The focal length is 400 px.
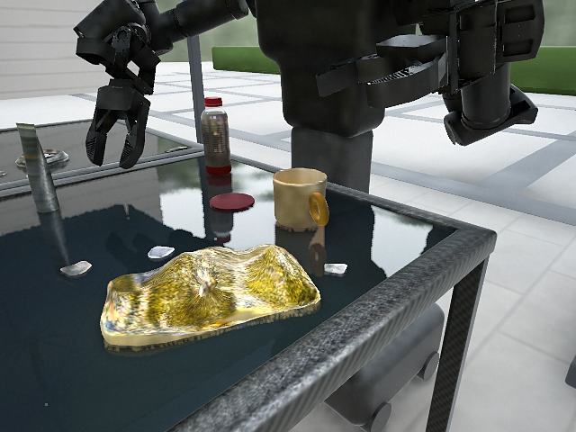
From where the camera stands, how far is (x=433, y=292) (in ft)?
1.66

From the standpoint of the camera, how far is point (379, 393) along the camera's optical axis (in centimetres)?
105.1

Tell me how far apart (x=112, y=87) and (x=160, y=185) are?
0.720ft

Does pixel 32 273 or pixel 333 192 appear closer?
pixel 32 273

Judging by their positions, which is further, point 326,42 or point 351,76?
point 326,42

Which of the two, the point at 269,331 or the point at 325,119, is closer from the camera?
the point at 269,331

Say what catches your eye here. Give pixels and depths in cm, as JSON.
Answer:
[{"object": "yellow snack wrapper", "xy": [176, 287], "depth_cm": 47.2}, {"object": "cream mug", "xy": [301, 210], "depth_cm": 64.3}, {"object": "tall striped container", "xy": [43, 197], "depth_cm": 72.2}, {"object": "clear bottle", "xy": [213, 134], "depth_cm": 88.5}]

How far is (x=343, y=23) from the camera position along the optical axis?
0.74 meters

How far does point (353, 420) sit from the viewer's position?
1.06 metres

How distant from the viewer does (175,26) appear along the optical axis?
103.1 centimetres

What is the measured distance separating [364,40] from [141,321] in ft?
2.01

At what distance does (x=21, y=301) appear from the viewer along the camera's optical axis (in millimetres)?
481

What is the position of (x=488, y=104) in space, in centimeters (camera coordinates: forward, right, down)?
(66.4, 33.5, -18.6)

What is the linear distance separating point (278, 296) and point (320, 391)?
0.13 m

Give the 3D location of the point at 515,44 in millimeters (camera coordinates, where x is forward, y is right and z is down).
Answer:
(533, 305, -230)

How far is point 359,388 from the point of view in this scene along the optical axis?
100.9 cm

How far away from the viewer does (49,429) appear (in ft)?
1.05

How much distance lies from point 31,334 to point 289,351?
279mm
